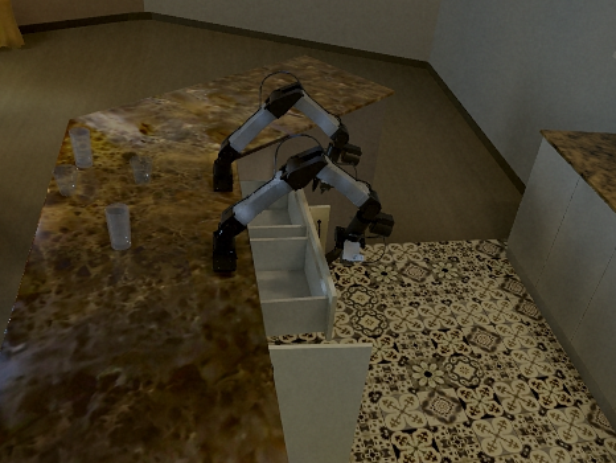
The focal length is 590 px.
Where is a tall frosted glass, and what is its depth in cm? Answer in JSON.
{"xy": [122, 210], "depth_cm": 179.2}
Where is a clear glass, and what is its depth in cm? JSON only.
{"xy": [62, 176], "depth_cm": 193.4}
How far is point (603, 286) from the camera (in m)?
2.879
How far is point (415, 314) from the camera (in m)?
3.297
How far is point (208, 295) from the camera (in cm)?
171.0
